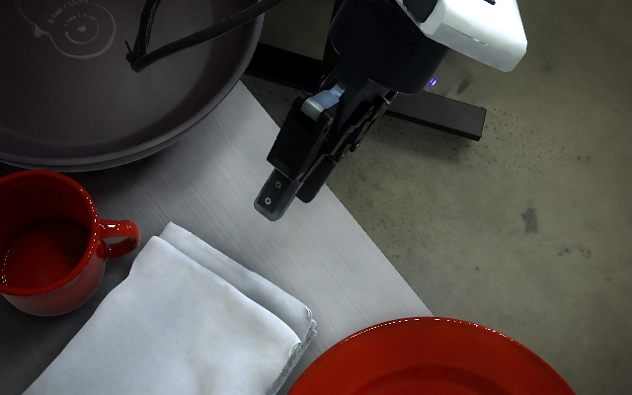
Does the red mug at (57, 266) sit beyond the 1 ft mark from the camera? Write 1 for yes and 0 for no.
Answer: 1
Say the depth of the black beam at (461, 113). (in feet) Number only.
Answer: 5.6
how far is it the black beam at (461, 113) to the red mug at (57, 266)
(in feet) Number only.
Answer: 4.0
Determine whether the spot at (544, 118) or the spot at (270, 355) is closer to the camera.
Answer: spot at (270, 355)
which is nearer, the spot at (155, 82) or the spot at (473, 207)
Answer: spot at (155, 82)
